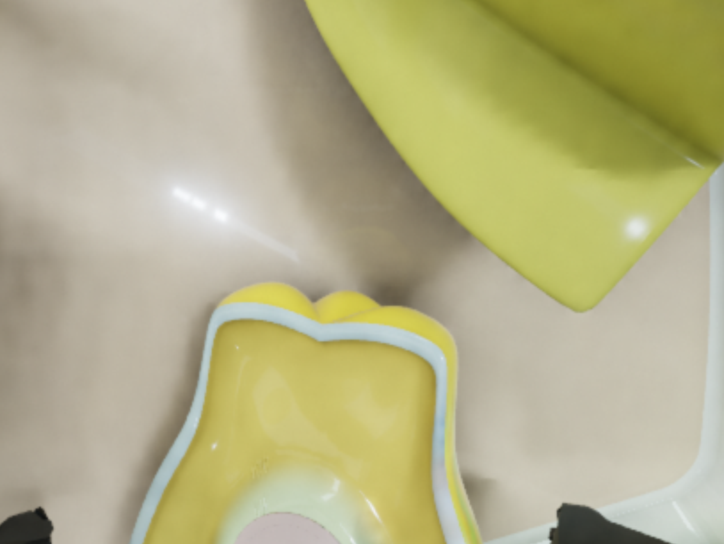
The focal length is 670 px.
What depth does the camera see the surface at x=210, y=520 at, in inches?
3.4 in

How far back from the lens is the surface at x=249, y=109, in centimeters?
8.1 cm

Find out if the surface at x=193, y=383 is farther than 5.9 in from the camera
No

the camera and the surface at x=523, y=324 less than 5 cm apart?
No

